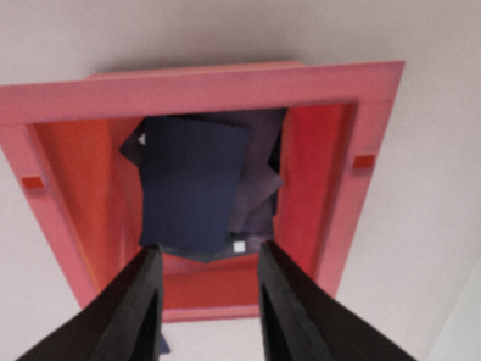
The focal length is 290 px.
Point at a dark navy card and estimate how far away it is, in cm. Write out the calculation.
Location: (188, 165)
Opposite edges: (143, 178), (236, 189)
Apparent size = √((236 - 143)² + (189 - 178)²) = 94 px
Actual size ≈ 5.4 cm
Distance = focal length × actual size / apparent size = 290 × 5.4 / 94 = 16.7 cm
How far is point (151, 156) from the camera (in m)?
0.160
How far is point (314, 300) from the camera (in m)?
0.062
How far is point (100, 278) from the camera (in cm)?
14.2
